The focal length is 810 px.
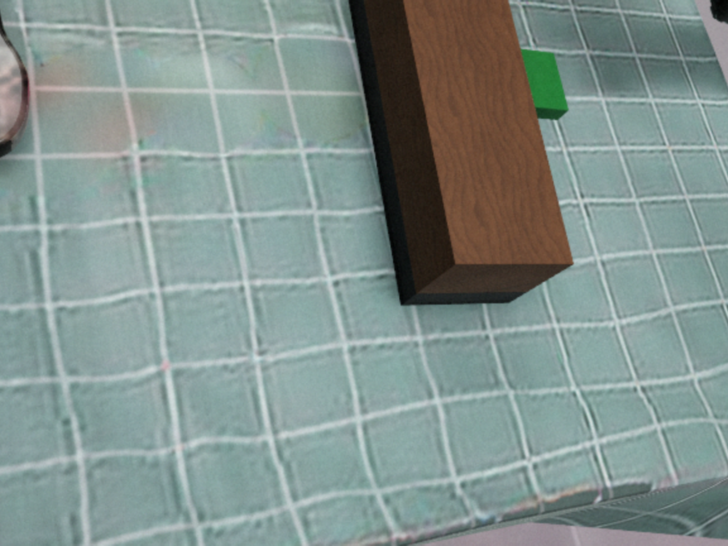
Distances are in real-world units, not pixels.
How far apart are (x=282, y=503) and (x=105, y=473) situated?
0.273 ft

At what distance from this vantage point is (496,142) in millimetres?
433

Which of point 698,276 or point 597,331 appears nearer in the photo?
point 597,331

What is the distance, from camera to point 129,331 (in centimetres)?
38.6

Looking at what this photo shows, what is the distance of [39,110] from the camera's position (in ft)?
1.339

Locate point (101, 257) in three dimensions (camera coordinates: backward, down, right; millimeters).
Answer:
(-393, -8, -128)

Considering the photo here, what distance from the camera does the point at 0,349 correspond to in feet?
1.183

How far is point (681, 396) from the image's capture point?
504 millimetres

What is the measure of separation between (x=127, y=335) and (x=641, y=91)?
1.354 ft

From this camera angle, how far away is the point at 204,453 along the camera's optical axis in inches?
14.92

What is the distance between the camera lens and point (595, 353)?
0.490m

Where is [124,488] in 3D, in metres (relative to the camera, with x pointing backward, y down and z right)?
(-0.360, 0.096, -0.107)

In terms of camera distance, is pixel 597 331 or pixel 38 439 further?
pixel 597 331

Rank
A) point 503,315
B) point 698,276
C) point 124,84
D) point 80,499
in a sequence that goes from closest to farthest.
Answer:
point 80,499 < point 124,84 < point 503,315 < point 698,276

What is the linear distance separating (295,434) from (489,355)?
126 millimetres

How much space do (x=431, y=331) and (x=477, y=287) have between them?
3.7cm

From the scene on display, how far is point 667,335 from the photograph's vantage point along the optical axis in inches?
20.37
